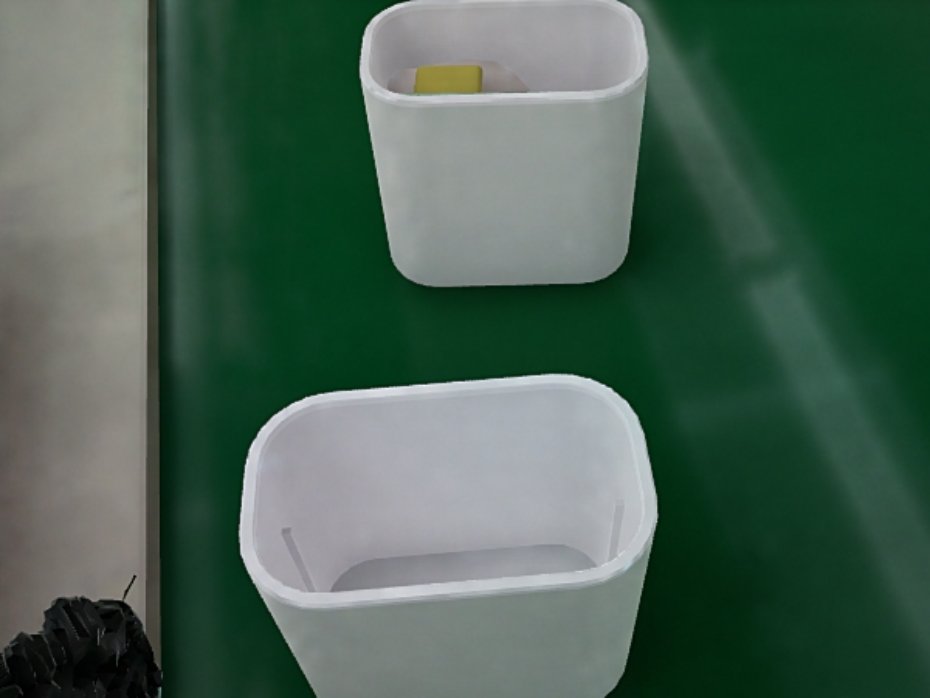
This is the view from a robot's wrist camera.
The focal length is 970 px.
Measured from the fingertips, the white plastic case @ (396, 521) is 4.3cm away.
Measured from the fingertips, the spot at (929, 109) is 16.1cm away.
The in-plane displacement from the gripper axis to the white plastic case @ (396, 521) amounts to 2.1cm left and 1.1cm down.
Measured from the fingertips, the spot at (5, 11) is 20.9cm away.
